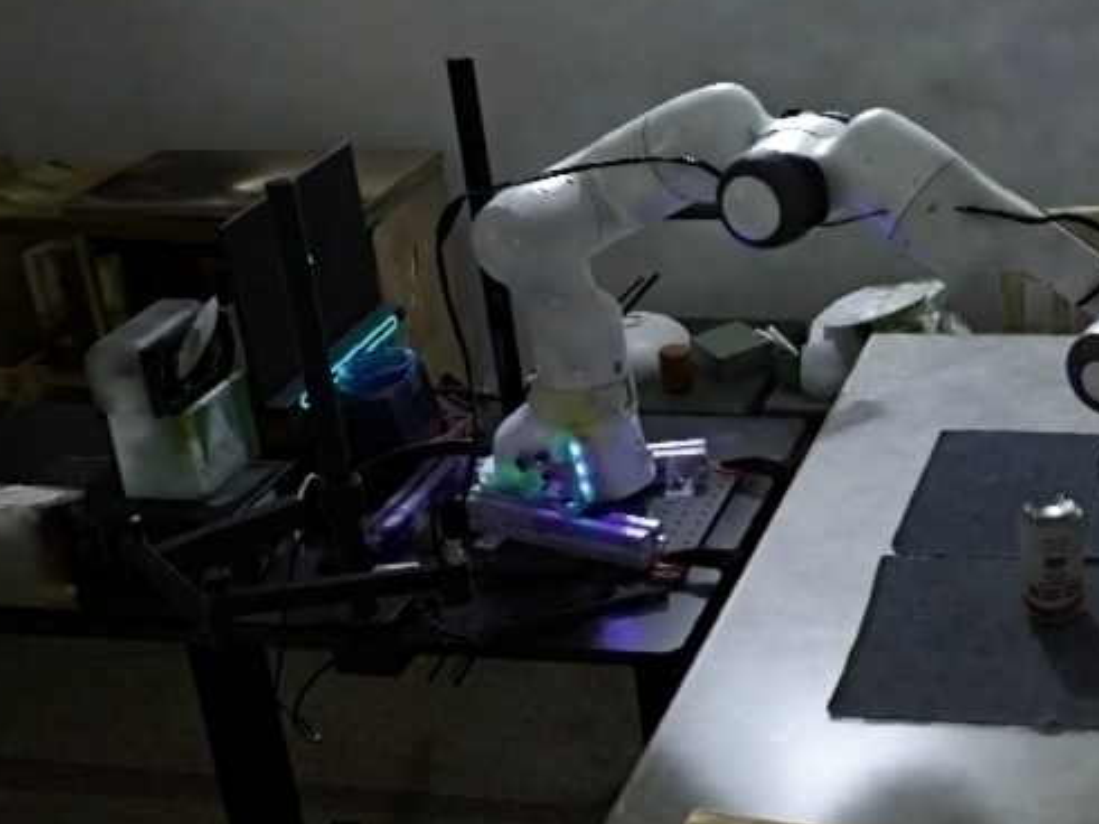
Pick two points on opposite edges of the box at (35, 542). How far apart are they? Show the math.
Real size ≈ 14.2 cm
Edge pixels: (35, 485), (35, 606)
Size in pixels = 606 - 485 = 121 px
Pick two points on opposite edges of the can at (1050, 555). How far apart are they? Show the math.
Real size ≈ 13.4 cm
Edge pixels: (1050, 494), (1050, 622)
Size in pixels = 622 - 494 = 128 px
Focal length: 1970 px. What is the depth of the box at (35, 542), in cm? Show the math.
Depth = focal length × real size / size in pixels = 1970 × 14.2 / 121 = 231.2 cm
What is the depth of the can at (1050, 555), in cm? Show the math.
Depth = focal length × real size / size in pixels = 1970 × 13.4 / 128 = 206.2 cm
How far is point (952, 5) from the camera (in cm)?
348.3
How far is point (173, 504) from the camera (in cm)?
231.4
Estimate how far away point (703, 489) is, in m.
2.446
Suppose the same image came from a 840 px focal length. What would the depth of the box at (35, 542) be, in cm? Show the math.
Depth = focal length × real size / size in pixels = 840 × 14.2 / 121 = 98.6 cm
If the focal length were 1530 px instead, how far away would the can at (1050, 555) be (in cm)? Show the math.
Depth = focal length × real size / size in pixels = 1530 × 13.4 / 128 = 160.2 cm
